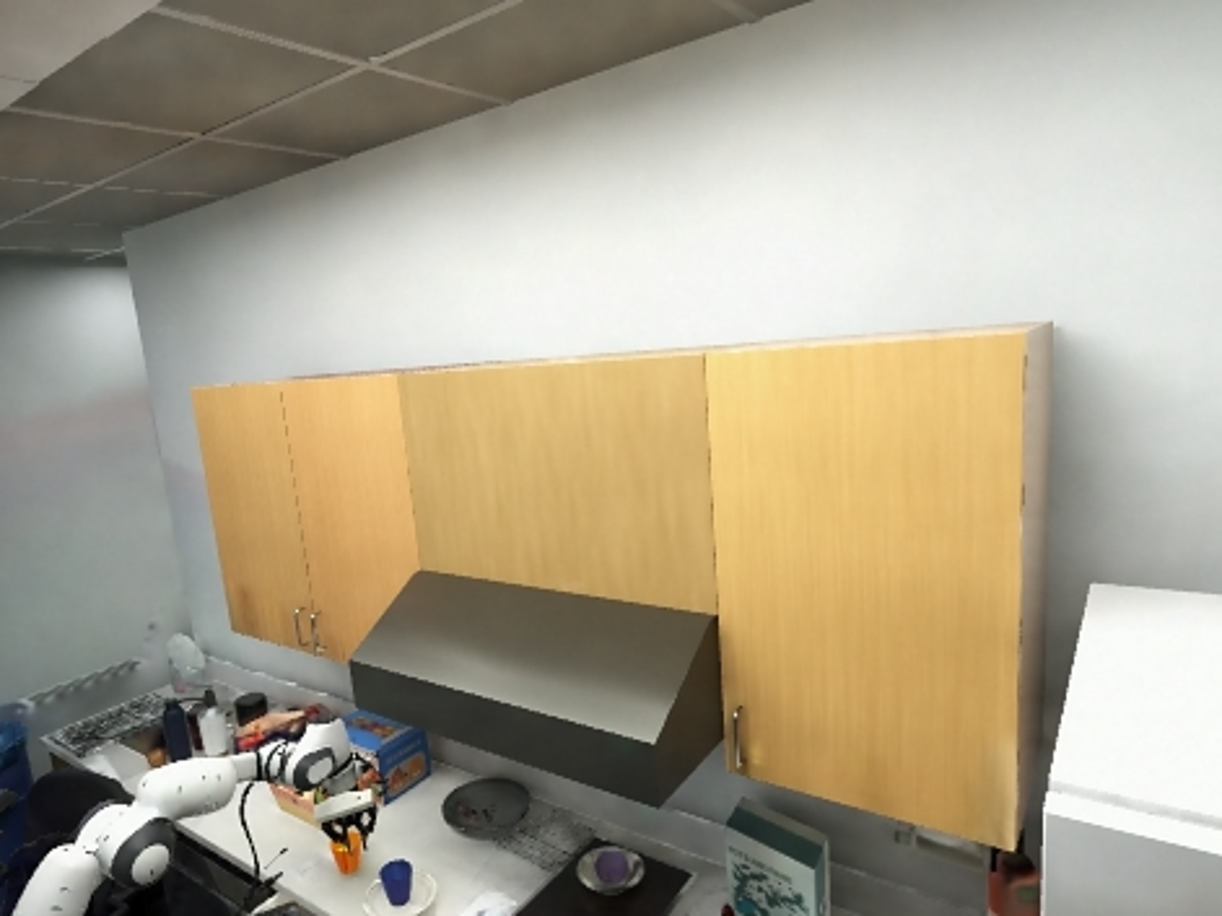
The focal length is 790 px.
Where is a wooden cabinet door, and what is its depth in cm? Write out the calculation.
Position in the image: (260, 445)
Opposite edges: (234, 384), (278, 646)
Apparent size = sqrt((278 - 234)^2 + (646 - 384)^2) = 266 px
True size: about 76.8 cm
Depth = focal length * true size / apparent size = 790 * 76.8 / 266 = 228.1 cm
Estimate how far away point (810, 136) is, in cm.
148.7
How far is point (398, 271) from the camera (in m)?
2.225
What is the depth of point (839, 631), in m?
1.261
